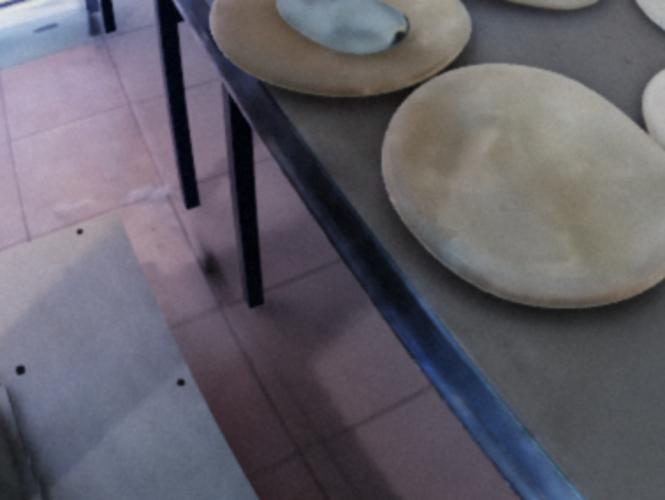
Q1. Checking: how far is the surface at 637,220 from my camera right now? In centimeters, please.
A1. around 27.7cm

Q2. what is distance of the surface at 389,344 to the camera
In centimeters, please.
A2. around 115.0cm

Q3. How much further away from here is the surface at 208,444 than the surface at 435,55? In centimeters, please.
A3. around 34.7cm

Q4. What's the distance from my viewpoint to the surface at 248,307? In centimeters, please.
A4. around 118.4cm

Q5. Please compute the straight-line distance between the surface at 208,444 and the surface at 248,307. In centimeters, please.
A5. around 50.3cm

